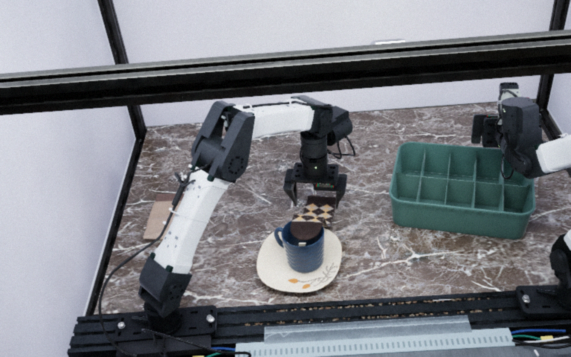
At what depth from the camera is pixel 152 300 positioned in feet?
3.884

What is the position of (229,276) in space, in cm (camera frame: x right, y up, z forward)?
(-12.1, -21.1, 133.6)

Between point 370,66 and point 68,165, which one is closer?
point 370,66

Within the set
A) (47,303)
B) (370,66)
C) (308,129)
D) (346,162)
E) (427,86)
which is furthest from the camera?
(427,86)

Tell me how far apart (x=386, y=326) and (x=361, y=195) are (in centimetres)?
39.6

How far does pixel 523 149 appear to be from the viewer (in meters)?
1.193

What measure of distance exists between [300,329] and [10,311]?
0.525 metres

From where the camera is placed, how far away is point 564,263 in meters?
1.121

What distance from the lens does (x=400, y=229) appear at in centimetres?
140.8

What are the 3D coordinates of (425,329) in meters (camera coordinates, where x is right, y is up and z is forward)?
(0.268, -0.289, 1.184)

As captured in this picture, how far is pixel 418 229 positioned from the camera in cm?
140.3

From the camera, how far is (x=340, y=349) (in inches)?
45.83

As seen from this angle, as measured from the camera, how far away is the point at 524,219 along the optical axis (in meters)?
1.307

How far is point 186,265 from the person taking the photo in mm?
1159

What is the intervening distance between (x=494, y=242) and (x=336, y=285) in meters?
0.364

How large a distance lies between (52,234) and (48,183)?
99mm
